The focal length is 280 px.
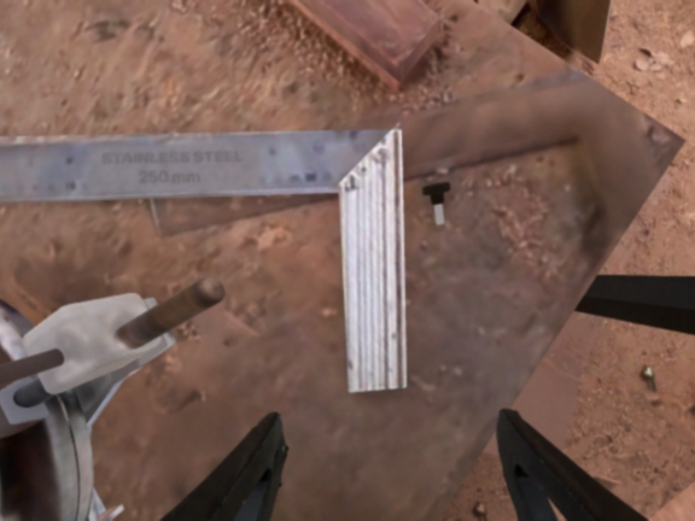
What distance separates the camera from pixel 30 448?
134 mm

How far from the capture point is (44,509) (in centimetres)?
13.6

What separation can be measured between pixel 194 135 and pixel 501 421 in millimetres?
207

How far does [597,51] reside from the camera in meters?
0.726

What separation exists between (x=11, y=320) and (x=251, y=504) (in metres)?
0.145

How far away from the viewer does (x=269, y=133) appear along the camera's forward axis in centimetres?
16.8

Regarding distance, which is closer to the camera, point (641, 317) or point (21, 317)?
point (21, 317)

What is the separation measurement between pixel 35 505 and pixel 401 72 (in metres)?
0.276

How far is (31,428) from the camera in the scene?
13.3 centimetres

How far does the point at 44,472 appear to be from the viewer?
0.437 feet

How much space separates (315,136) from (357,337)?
0.384 feet

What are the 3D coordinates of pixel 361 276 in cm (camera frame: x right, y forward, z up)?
(1.0, 15.1, -0.9)

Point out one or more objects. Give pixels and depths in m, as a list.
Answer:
- small dark thumb screw [443, 187]: 0.146 m

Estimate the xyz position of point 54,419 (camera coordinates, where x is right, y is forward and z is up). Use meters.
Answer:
(-0.121, 0.131, -0.067)

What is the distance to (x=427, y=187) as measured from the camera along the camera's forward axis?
149mm

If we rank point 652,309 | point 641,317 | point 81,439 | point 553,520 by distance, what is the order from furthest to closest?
point 641,317
point 652,309
point 81,439
point 553,520

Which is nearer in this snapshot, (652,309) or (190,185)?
(190,185)

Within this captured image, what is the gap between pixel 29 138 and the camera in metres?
0.189
